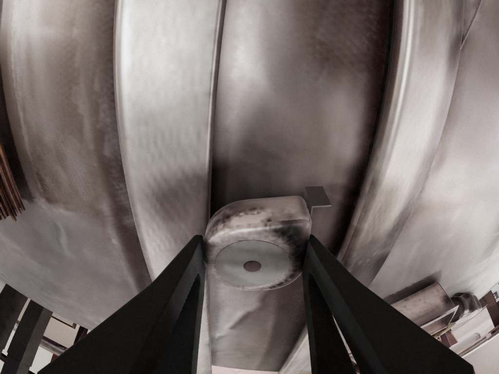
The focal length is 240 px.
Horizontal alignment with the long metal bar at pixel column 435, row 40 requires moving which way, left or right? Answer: I'm going with right.
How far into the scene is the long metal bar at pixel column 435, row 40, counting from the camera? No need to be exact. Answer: 2 inches, roughly.
